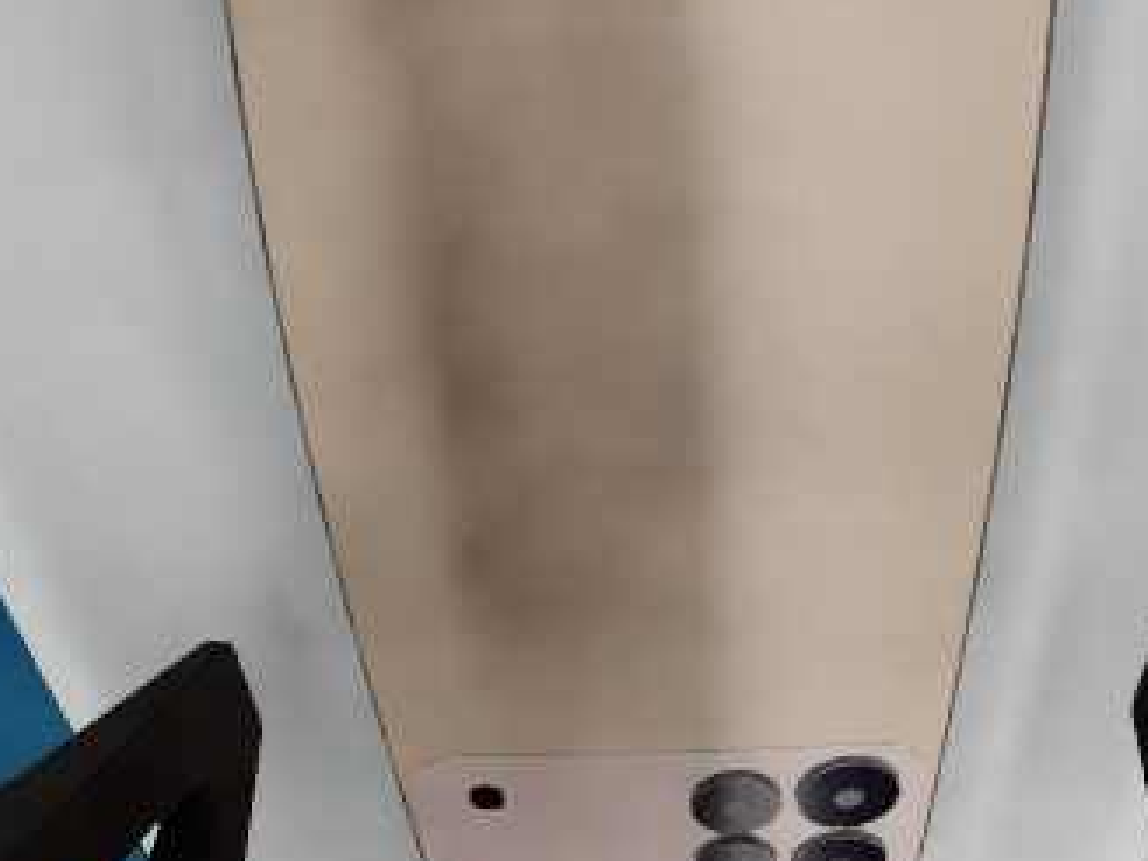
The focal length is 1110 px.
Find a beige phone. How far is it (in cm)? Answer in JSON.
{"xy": [586, 432], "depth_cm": 11.9}
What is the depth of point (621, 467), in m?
0.121
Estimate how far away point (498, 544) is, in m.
0.126
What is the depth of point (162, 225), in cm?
11.2
